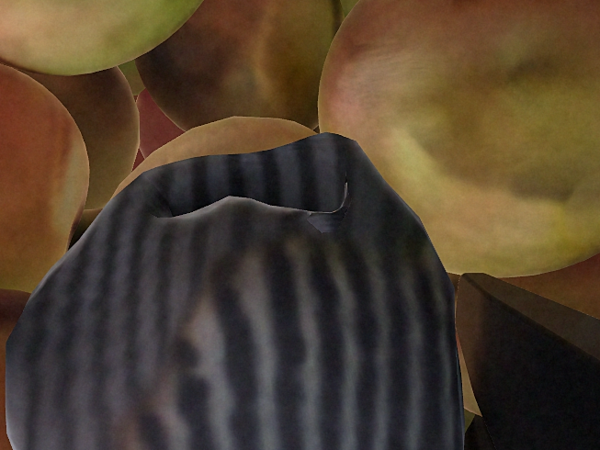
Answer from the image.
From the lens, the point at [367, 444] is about 9.9 cm away.
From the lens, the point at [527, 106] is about 14.0 cm away.
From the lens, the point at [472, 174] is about 13.8 cm away.
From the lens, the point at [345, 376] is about 9.3 cm away.
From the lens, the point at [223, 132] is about 13.3 cm away.
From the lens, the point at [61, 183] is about 16.3 cm away.
